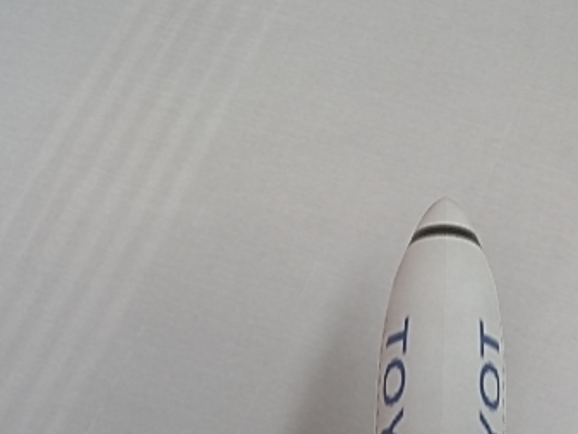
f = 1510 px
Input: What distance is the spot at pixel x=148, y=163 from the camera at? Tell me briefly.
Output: The depth is 305 millimeters.
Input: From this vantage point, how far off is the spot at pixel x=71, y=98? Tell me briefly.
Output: 314 millimeters, roughly.
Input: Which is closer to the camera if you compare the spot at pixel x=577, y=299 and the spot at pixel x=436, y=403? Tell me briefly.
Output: Closer: the spot at pixel x=436, y=403
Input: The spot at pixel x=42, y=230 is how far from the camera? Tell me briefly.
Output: The depth is 299 millimeters.
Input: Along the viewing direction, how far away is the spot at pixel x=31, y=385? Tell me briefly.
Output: 282 millimeters from the camera.
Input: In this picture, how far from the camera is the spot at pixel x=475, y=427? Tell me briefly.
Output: I'd estimate 164 millimeters.
